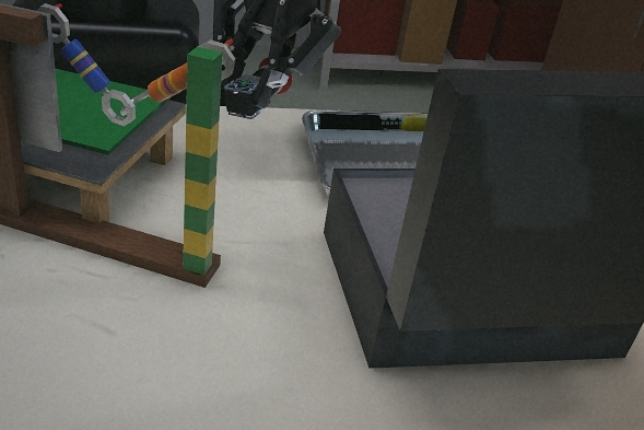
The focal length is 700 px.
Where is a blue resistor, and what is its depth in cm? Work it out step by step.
Position in the image: (74, 47)
Opposite edges: (41, 5), (129, 122)
Span in pixels = √((129 − 41)² + (122 − 5)²) = 146 px
Real span ≈ 11.4 cm
Distance = focal length × real span ÷ span in pixels = 700 × 11.4 ÷ 146 = 54.7 cm
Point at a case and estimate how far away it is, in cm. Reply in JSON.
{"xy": [536, 174], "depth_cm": 40.2}
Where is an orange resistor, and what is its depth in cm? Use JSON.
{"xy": [171, 80], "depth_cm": 53.6}
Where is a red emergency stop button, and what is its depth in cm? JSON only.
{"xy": [238, 96], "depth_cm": 68.8}
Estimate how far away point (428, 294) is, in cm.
44.4
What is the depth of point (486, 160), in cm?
39.2
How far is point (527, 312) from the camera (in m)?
0.463
